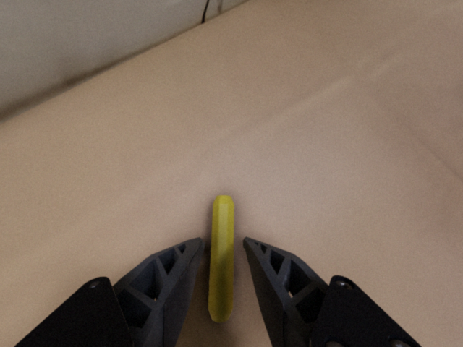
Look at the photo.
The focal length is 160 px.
| L/R of the spot at pixel 367,233 w.r.t. gripper | right |
| nearest fingertip candidate the spot at pixel 350,204 vs the spot at pixel 226,48 | the spot at pixel 350,204 |
| the spot at pixel 367,233 distance along gripper axis | 20 mm |
